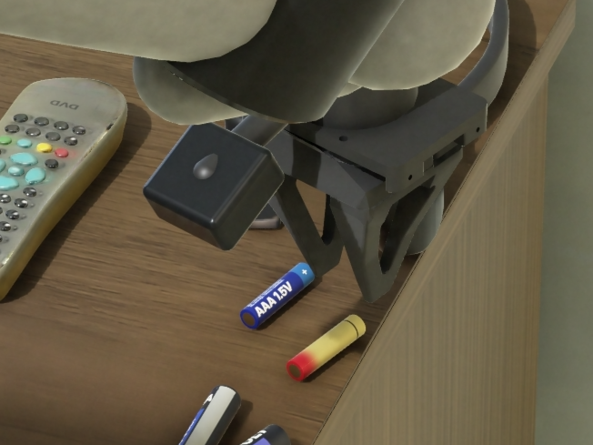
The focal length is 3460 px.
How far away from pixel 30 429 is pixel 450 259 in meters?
0.29

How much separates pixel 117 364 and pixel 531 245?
384 millimetres

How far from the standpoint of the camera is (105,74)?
5.651ft

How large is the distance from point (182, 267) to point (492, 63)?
197 mm

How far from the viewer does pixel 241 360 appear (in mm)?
1535

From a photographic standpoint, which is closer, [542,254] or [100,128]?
[100,128]

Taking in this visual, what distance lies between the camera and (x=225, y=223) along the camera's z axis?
1395 mm

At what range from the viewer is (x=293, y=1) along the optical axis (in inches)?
41.06

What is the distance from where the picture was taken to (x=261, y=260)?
1595 mm

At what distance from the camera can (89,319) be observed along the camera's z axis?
156.0 cm

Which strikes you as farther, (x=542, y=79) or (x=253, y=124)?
(x=542, y=79)

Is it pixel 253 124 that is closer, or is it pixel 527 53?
pixel 253 124

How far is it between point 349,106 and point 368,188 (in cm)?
3.5

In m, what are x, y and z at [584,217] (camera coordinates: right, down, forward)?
(0.157, -0.003, 1.886)

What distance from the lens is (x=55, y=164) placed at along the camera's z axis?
161.5 centimetres

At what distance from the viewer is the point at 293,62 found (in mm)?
1055

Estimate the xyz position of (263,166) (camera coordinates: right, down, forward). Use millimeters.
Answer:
(-13, -23, 1401)
